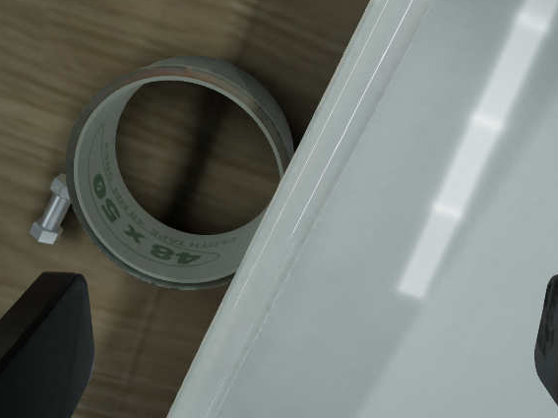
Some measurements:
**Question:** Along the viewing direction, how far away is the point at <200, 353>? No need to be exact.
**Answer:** 19 centimeters.

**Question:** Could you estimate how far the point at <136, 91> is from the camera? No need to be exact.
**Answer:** It's 25 centimeters away.

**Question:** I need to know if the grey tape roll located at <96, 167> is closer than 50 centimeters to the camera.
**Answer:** Yes

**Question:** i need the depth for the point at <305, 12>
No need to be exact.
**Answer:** Approximately 24 centimeters.

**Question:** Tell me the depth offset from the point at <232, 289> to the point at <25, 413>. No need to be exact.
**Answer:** My estimate is -10 centimeters.

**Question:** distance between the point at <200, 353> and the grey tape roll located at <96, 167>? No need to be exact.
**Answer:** I get 9 centimeters.

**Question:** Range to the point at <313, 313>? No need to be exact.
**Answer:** 28 centimeters, roughly.

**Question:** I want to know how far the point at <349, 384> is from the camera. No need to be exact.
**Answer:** The depth is 30 centimeters.

